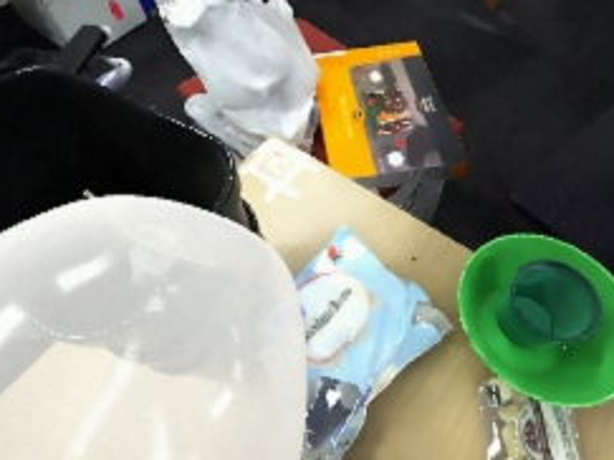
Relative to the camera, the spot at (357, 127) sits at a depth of 76.6 centimeters.
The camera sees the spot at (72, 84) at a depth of 26.2 centimeters.
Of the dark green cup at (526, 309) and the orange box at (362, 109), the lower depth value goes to the dark green cup.
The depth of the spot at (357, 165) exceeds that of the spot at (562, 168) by 17.7 centimeters.
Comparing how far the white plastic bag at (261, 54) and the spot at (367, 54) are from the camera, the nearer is the white plastic bag at (261, 54).
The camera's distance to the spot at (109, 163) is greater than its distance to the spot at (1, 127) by 8.3 centimeters.
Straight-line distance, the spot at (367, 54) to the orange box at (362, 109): 17.5 centimeters.
